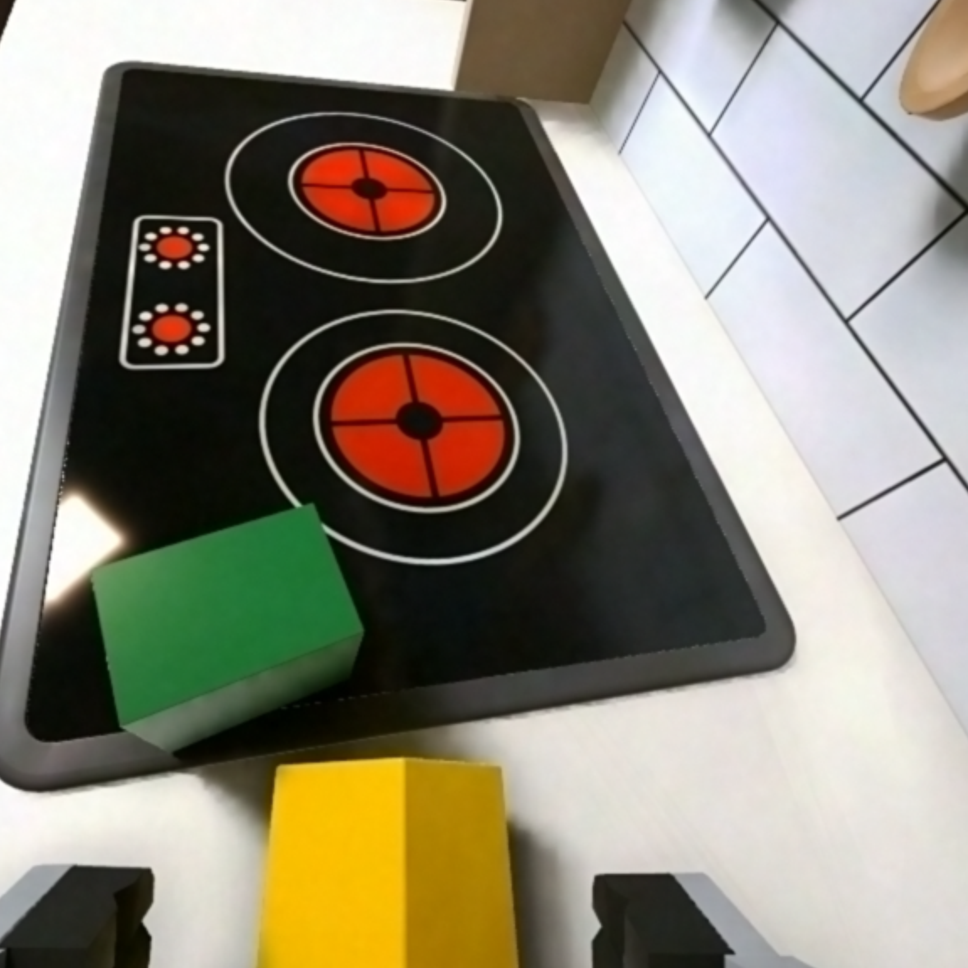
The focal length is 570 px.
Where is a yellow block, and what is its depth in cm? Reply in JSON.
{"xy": [399, 891], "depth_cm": 8.0}
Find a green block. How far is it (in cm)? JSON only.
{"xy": [226, 667], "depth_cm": 8.9}
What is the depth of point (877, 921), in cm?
12.2
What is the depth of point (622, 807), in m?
0.12
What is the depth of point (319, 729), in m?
0.12
